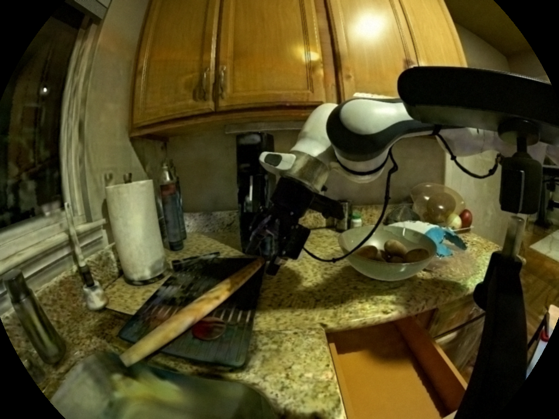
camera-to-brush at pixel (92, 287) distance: 34.7 cm
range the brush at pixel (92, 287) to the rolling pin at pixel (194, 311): 31.3 cm
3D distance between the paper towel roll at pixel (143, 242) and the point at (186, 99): 47.8 cm
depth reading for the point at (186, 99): 57.6 cm
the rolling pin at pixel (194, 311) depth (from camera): 34.6 cm
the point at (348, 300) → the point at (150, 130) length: 81.8 cm
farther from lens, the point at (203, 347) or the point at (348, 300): the point at (348, 300)
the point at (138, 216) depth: 47.8 cm
